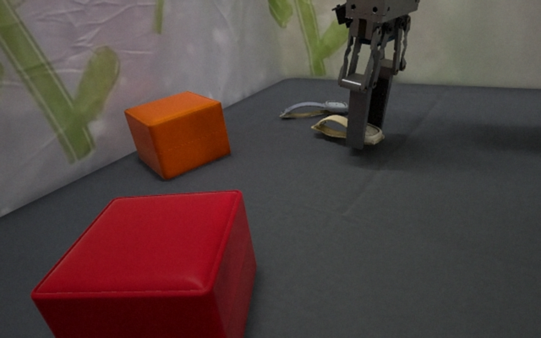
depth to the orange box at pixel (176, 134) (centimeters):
44.0
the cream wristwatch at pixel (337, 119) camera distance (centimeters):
46.8
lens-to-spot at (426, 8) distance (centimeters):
59.8
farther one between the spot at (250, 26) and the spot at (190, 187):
spot at (250, 26)
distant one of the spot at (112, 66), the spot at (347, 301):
spot at (112, 66)
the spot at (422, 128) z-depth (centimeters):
49.0
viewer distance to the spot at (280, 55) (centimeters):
79.1
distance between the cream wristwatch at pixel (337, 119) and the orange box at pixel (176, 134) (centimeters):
20.3
